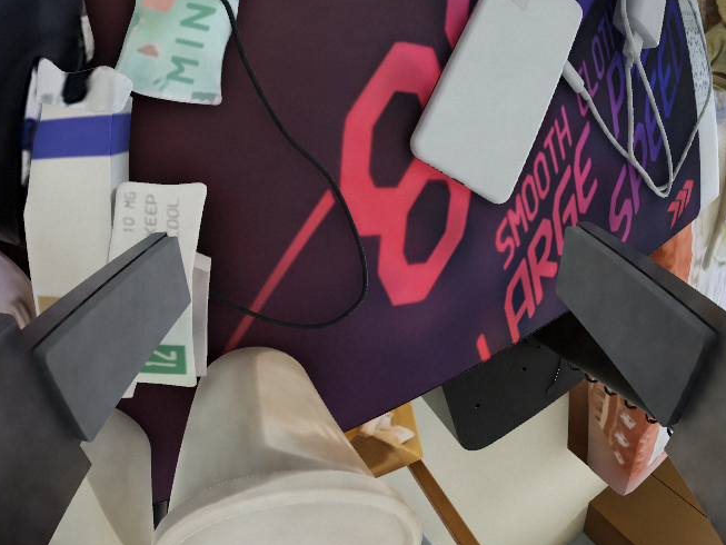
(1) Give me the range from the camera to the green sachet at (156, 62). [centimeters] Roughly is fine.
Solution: 14 centimeters
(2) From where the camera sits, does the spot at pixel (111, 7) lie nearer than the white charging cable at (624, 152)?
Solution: yep
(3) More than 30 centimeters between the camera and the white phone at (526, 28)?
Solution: nope
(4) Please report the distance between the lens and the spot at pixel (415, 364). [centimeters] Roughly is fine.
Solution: 25 centimeters
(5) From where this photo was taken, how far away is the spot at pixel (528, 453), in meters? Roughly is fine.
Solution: 1.60 meters
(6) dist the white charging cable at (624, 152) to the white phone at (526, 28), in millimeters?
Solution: 133 millimeters
